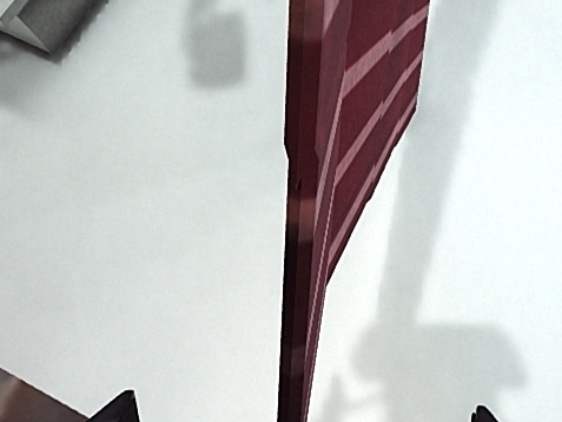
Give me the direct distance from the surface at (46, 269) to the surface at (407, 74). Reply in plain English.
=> Roughly 243 mm in a straight line.
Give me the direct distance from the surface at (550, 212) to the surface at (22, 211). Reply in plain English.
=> Roughly 324 mm in a straight line.
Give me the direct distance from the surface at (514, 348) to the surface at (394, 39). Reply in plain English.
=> Roughly 185 mm in a straight line.
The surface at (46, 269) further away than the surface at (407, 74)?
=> Yes
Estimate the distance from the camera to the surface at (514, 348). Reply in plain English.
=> I'd estimate 301 mm.
